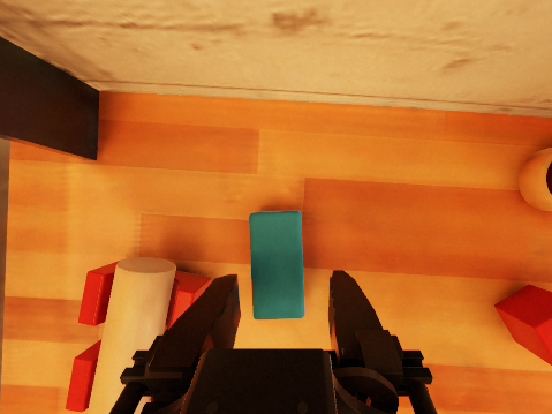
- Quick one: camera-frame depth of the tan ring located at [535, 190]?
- Roughly 14.3cm
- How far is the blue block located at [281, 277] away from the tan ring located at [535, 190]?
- Roughly 16.3cm
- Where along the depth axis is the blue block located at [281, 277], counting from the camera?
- Roughly 14.3cm
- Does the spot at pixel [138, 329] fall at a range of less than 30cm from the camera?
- Yes
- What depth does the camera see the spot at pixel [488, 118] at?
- Roughly 15.6cm
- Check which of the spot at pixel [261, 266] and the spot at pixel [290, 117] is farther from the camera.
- The spot at pixel [290, 117]
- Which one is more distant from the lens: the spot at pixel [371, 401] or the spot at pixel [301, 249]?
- The spot at pixel [301, 249]
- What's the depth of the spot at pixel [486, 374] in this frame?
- Roughly 16.0cm
